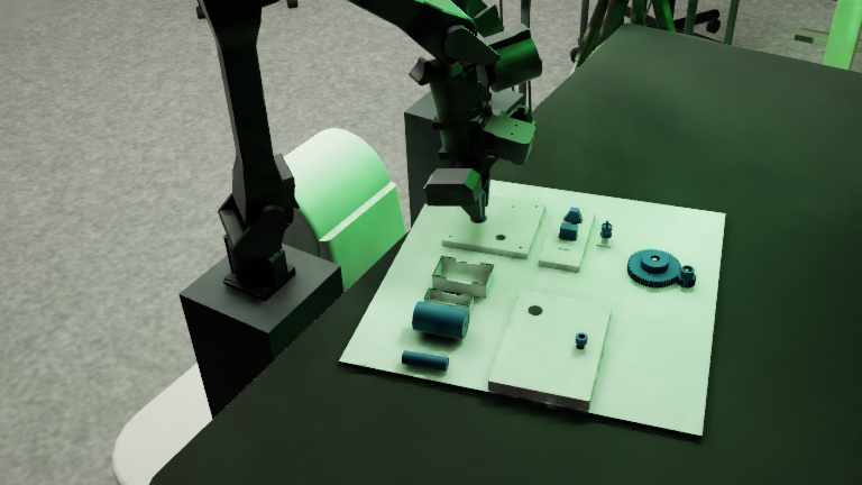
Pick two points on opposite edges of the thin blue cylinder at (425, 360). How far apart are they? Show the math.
True span ≈ 5.1 cm
Opposite edges: (401, 356), (448, 364)
Apparent span = sqrt((448 - 401)^2 + (364 - 356)^2) = 48 px
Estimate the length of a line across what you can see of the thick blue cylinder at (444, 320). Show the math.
True span ≈ 6.2 cm
Opposite edges: (413, 315), (468, 324)
Apparent span = sqrt((468 - 413)^2 + (324 - 315)^2) = 56 px
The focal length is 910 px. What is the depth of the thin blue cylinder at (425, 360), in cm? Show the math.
Distance from the camera = focal length * true span / apparent span = 910 * 5.1 / 48 = 96.7 cm
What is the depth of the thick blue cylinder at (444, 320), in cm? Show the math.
Distance from the camera = focal length * true span / apparent span = 910 * 6.2 / 56 = 100.8 cm
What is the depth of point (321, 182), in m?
1.289
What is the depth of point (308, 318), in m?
1.107
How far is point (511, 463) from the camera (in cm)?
88.3
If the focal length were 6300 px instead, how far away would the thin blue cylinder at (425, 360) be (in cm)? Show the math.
Distance from the camera = focal length * true span / apparent span = 6300 * 5.1 / 48 = 669.4 cm
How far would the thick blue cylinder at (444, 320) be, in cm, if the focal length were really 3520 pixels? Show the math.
Distance from the camera = focal length * true span / apparent span = 3520 * 6.2 / 56 = 389.7 cm
